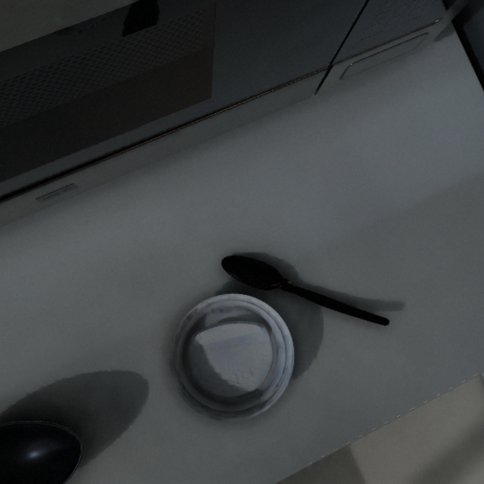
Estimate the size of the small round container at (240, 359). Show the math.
True size ≈ 9.4 cm
Edges: (231, 294), (231, 421)
Size in pixels = 421 - 294 = 127 px
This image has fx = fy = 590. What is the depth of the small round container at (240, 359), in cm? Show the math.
Distance = focal length · true size / size in pixels = 590 · 9.4 / 127 = 43.7 cm
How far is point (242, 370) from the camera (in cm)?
45.5
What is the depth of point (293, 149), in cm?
47.8
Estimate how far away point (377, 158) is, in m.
0.49
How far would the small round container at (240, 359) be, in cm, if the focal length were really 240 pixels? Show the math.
Distance = focal length · true size / size in pixels = 240 · 9.4 / 127 = 17.8 cm
